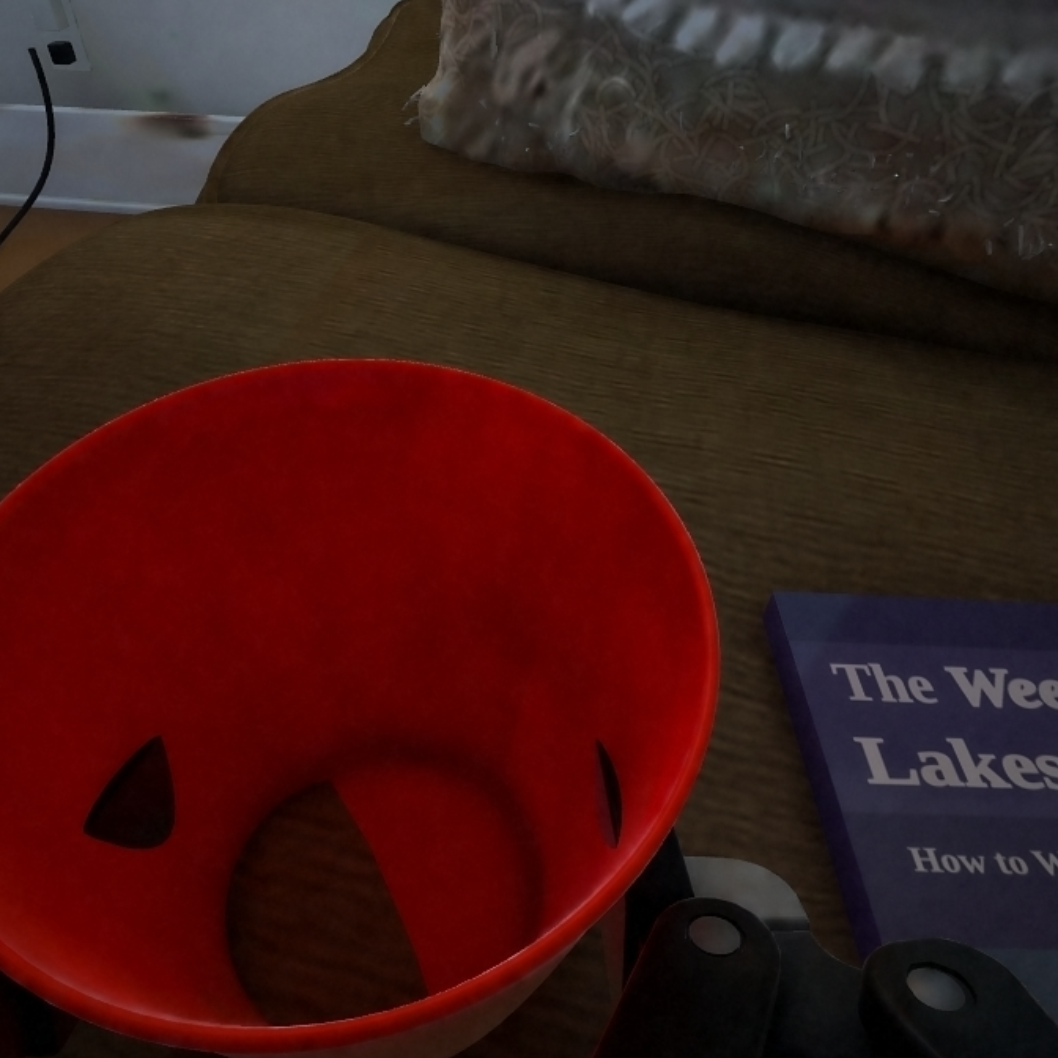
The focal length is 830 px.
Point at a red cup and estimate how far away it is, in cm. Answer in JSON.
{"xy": [528, 554], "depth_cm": 11.7}
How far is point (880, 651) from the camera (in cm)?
18.4
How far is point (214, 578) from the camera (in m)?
0.117
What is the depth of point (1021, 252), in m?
0.297
